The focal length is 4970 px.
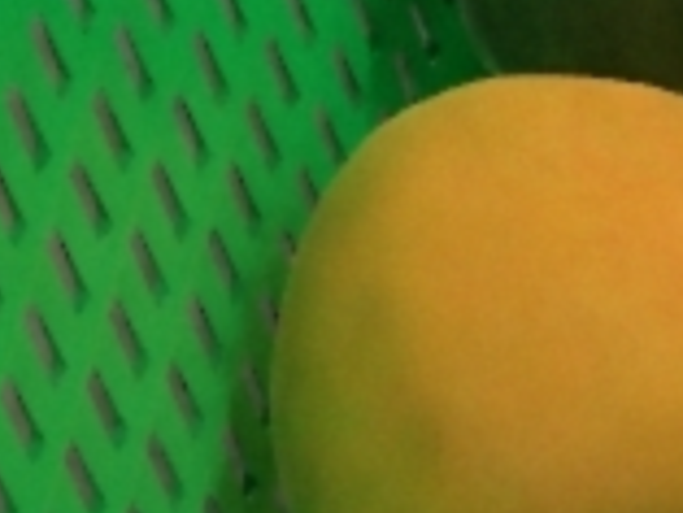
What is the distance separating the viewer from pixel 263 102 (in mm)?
418

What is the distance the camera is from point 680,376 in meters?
0.387

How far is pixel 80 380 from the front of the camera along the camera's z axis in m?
0.379

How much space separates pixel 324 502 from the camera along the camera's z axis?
1.325 feet

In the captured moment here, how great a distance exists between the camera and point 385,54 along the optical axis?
446mm

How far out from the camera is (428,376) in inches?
15.43
